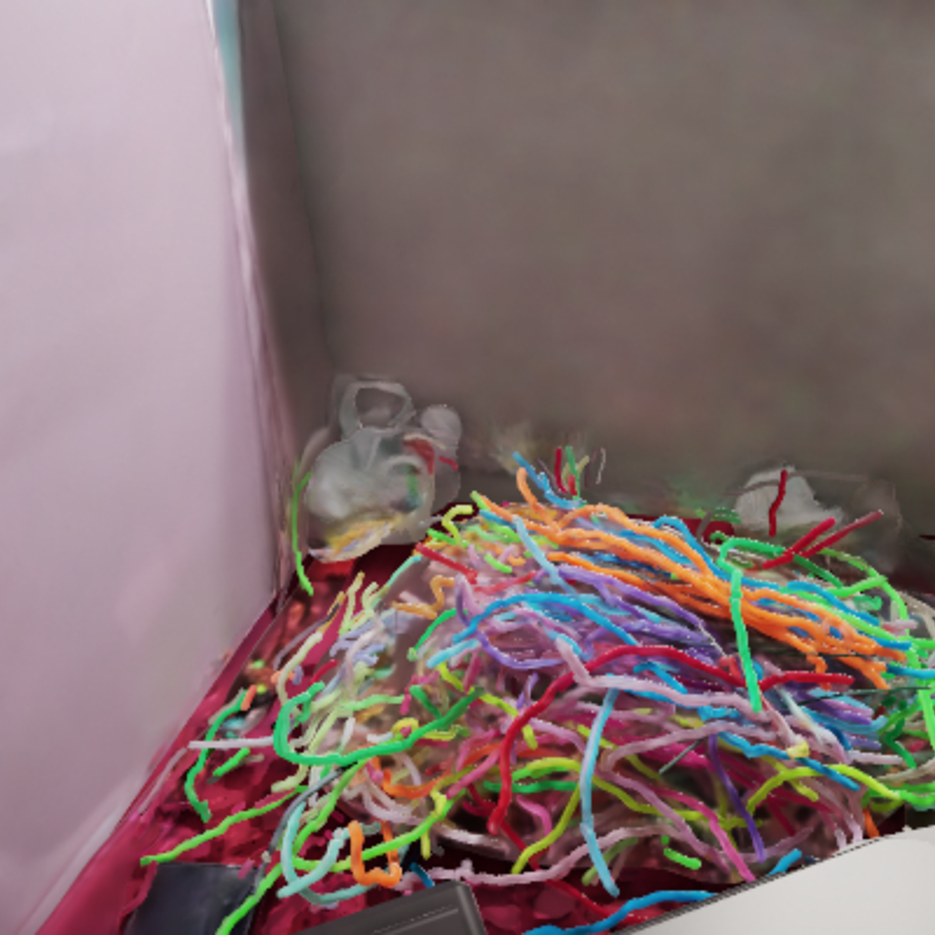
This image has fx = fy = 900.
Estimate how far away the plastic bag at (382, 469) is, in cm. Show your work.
Actual size: about 15.5 cm
Edges: (382, 383), (382, 544)
Size in the image = 544 - 383 = 161 px
Depth = focal length * actual size / size in the image = 900 * 15.5 / 161 = 86.6 cm
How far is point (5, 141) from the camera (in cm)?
51.0
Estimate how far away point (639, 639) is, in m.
0.58
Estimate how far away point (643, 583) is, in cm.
60.3
